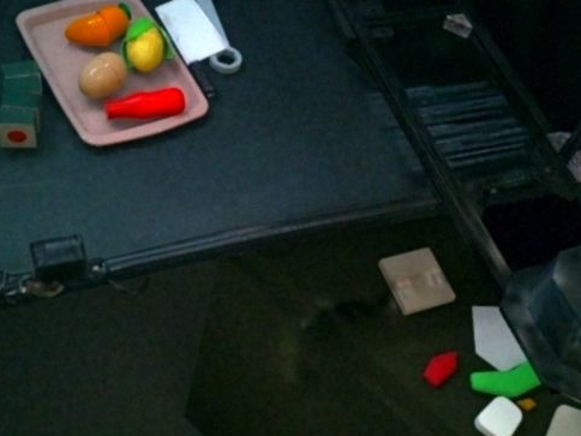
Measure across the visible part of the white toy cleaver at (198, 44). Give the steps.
Actual span ≈ 5.2 cm
Opposite edges: (181, 55), (218, 33)
Span in pixels = √((218 - 181)² + (55 - 33)²) = 43 px
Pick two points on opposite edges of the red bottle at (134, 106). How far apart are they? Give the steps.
Actual span ≈ 8.6 cm
Opposite edges: (104, 111), (184, 99)
Span in pixels = √((184 - 104)² + (111 - 99)²) = 81 px
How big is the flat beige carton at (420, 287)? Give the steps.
Actual span ≈ 8.0 cm
Opposite edges: (403, 253), (430, 307)
Span in pixels = √((430 - 403)² + (307 - 253)²) = 60 px
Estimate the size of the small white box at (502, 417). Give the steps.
Actual span ≈ 5.4 cm
Opposite edges: (485, 435), (516, 404)
Span in pixels = √((516 - 485)² + (435 - 404)²) = 44 px
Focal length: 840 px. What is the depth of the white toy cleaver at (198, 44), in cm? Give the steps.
Depth = focal length · actual span / span in pixels = 840 · 5.2 / 43 = 101.6 cm
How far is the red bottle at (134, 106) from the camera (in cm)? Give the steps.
Depth = focal length · actual span / span in pixels = 840 · 8.6 / 81 = 89.2 cm
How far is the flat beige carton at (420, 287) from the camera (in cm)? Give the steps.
Depth = focal length · actual span / span in pixels = 840 · 8.0 / 60 = 112.0 cm
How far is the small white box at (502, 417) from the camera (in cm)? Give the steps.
Depth = focal length · actual span / span in pixels = 840 · 5.4 / 44 = 103.1 cm
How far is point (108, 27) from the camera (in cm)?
94.8
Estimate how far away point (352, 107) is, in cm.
100.7
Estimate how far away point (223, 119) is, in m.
0.95
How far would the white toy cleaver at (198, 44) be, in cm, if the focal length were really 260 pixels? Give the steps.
Depth = focal length · actual span / span in pixels = 260 · 5.2 / 43 = 31.4 cm
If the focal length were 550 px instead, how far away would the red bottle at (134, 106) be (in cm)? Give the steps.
Depth = focal length · actual span / span in pixels = 550 · 8.6 / 81 = 58.4 cm
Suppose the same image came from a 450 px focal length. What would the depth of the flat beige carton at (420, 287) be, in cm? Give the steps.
Depth = focal length · actual span / span in pixels = 450 · 8.0 / 60 = 60.0 cm
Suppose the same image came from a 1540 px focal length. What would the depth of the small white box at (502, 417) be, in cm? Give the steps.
Depth = focal length · actual span / span in pixels = 1540 · 5.4 / 44 = 189.0 cm
